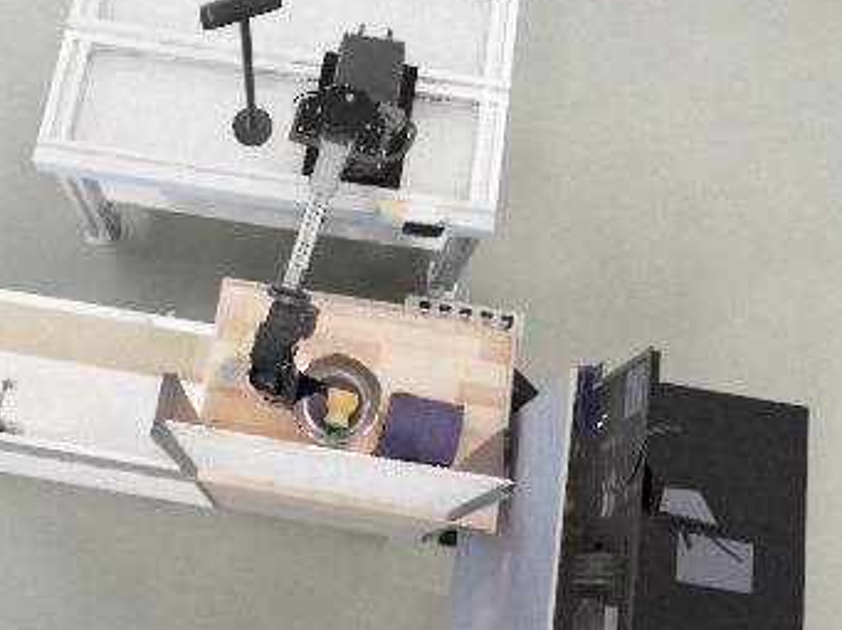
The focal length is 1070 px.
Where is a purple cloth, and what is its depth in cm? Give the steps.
Pixel: (428, 418)
Endpoints: (384, 422), (459, 441)
Span in the image = √((459 − 384)² + (441 − 422)²) = 77 px
True span ≈ 10.0 cm
Distance from the camera = focal length × true span / span in the image = 1070 × 10.0 / 77 = 139.0 cm
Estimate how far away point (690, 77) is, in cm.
215.1
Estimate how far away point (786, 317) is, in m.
2.003
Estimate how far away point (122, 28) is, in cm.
157.9
